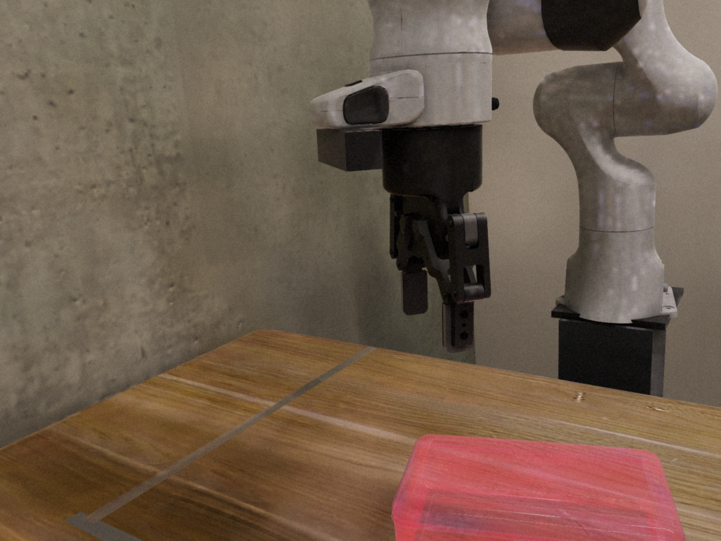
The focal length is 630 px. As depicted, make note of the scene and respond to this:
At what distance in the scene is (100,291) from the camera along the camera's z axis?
0.826 metres

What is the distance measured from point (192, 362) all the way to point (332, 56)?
635mm

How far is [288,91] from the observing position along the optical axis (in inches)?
43.58

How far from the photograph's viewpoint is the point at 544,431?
678 millimetres

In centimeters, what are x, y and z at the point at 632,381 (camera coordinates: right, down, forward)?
(42.1, 17.1, 97.9)

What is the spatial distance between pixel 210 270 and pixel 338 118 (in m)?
0.614

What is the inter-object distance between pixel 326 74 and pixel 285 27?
13.0 centimetres

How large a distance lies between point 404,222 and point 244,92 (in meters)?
0.622

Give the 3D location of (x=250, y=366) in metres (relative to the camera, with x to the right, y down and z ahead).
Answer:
(-0.159, 0.139, 0.915)

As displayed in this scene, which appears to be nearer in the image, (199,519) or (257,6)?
(199,519)

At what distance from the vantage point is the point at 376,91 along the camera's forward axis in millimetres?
418

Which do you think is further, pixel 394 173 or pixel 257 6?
pixel 257 6

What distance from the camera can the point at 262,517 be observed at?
566 mm

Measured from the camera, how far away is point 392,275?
1443 millimetres

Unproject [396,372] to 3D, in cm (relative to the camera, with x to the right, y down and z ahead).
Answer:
(4.9, 13.9, 85.7)

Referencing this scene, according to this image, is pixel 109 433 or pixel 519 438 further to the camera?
pixel 109 433

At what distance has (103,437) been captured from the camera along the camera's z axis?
73.6 centimetres

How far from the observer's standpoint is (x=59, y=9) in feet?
2.481

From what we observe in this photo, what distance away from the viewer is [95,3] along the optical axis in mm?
794

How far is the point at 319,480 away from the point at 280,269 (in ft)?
1.809

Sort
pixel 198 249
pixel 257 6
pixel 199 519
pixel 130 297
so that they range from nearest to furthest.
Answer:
pixel 199 519
pixel 130 297
pixel 198 249
pixel 257 6

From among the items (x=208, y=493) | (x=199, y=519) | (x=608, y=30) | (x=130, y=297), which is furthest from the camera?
(x=130, y=297)

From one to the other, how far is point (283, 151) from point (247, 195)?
4.73 inches
